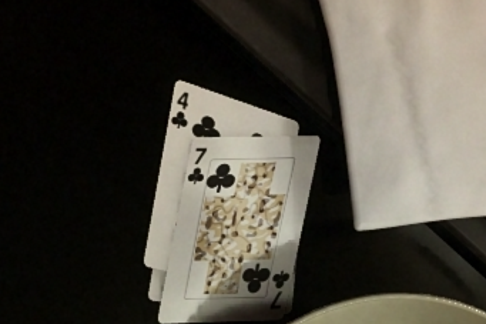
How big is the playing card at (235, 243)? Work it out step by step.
True span ≈ 8.5 cm
Edges: (220, 322), (257, 137)
Span in the image = √((257 − 220)² + (322 − 137)²) = 189 px
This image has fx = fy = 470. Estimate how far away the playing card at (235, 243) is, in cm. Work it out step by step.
Depth = focal length × true span ÷ span in the image = 470 × 8.5 ÷ 189 = 21.1 cm
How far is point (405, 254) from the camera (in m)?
0.24
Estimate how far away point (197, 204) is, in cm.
21.0
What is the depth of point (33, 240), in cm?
21.1
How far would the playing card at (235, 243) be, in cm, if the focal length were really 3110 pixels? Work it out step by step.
Depth = focal length × true span ÷ span in the image = 3110 × 8.5 ÷ 189 = 139.9 cm
